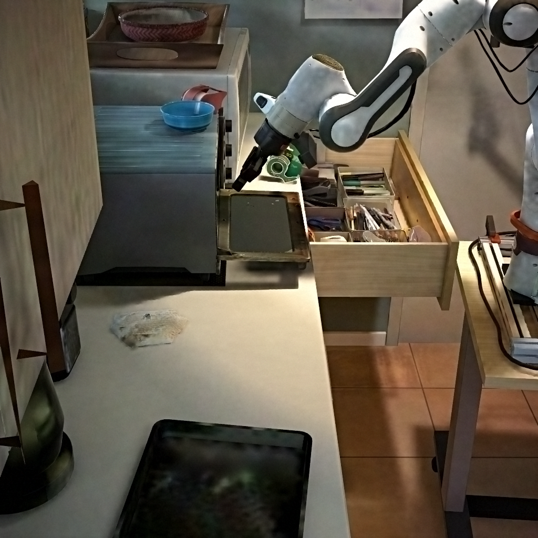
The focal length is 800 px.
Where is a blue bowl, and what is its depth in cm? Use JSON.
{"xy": [199, 113], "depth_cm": 178.4}
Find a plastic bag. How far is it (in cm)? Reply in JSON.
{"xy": [134, 332], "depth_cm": 148.0}
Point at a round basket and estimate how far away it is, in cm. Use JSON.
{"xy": [176, 26], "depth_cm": 211.0}
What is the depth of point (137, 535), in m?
1.071
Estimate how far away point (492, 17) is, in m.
1.531
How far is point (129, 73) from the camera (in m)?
1.935
